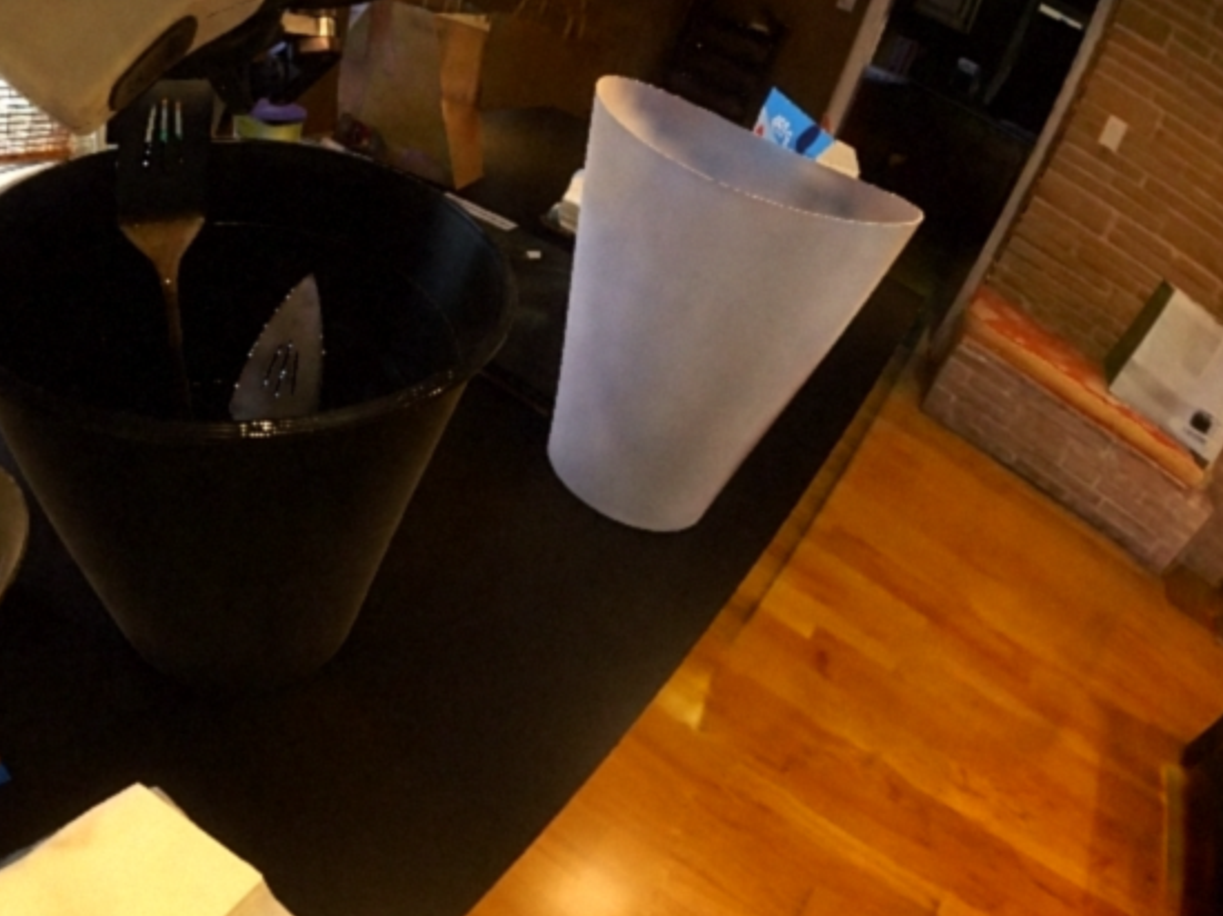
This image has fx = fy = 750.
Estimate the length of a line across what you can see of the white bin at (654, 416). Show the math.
Physical span ≈ 34.7 cm
Opposite edges: (597, 508), (765, 138)
Span in pixels = √((765 - 597)² + (508 - 138)²) = 406 px
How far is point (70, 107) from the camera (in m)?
0.149
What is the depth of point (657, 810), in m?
1.159
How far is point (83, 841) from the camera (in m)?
0.269
